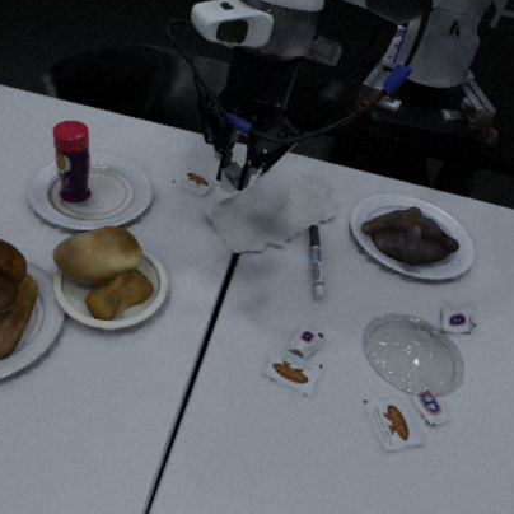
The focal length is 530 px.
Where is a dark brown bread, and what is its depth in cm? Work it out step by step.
Pixel: (398, 229)
Opposite edges: (382, 215), (437, 261)
Span in the image = sqrt((437 - 382)**2 + (261 - 215)**2) = 72 px
True span ~ 10.7 cm
Depth = focal length * true span / span in the image = 530 * 10.7 / 72 = 78.8 cm
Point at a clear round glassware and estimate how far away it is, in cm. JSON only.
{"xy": [412, 354], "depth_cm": 63.4}
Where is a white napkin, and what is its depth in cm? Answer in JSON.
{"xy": [289, 202], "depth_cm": 86.6}
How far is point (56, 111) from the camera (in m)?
1.00
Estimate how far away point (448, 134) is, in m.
1.05
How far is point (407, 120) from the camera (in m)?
1.07
